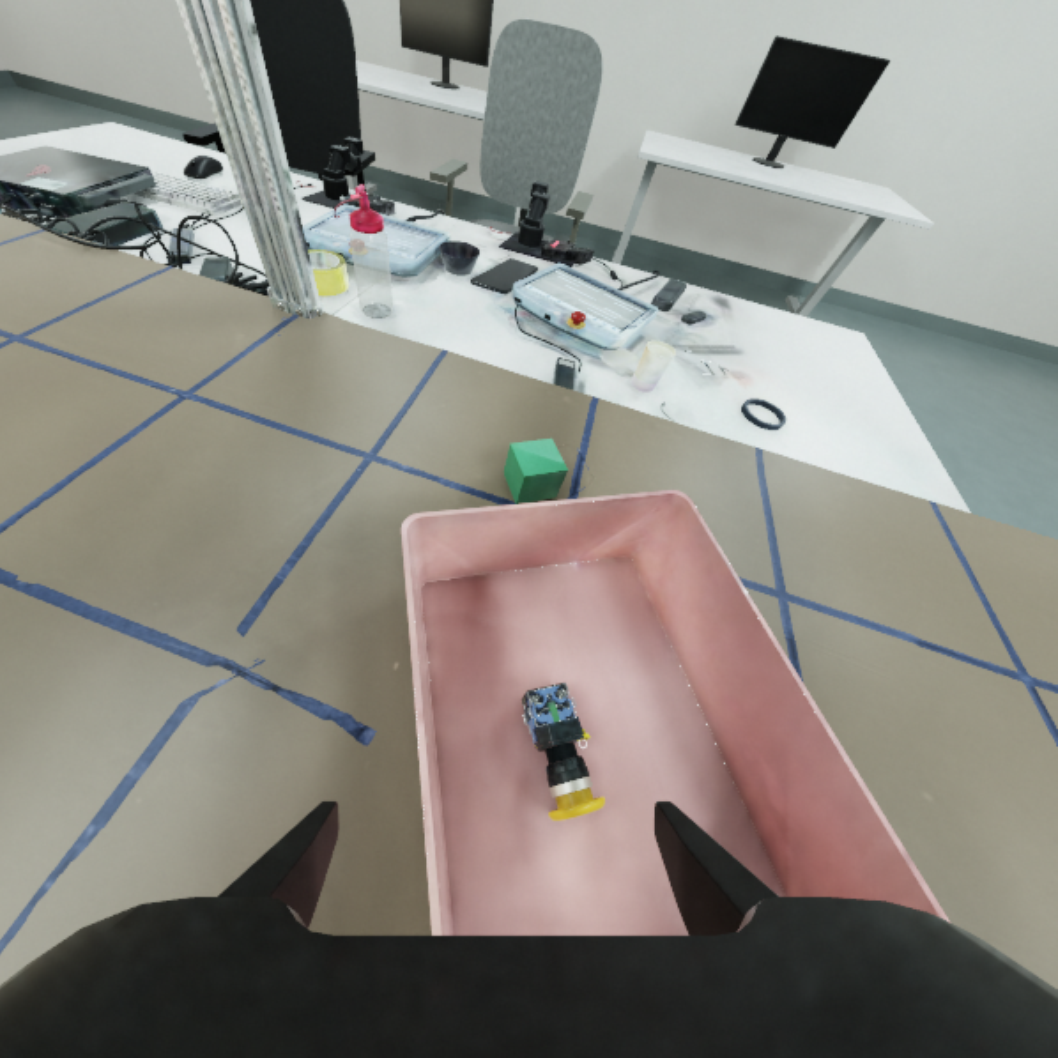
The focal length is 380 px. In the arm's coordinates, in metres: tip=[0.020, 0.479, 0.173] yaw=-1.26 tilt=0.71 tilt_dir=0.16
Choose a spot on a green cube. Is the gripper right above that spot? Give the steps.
Green cube: pixel (536, 459)
Going straight down, the gripper lands at: (457, 795)
Offset right in the picture ≈ 0.067 m
Offset up in the picture ≈ 0.282 m
Picture right, in the arm's axes = (cos(yaw), sin(yaw)) = (cos(-1.26), sin(-1.26)) = (0.306, -0.952)
Picture up, in the arm's axes = (-sin(yaw), cos(yaw)) = (0.952, 0.306)
Move = offset right × picture right + offset up × picture up = 0.067 × (0.306, -0.952) + 0.282 × (0.952, 0.306) = (0.289, 0.023) m
New position = tip + move = (0.020, 0.479) + (0.289, 0.023) = (0.309, 0.502) m
Distance to move = √(0.289² + 0.023²) = 0.290 m
Lined up (within 0.02 m)? 0.290 ≥ 0.02, so no
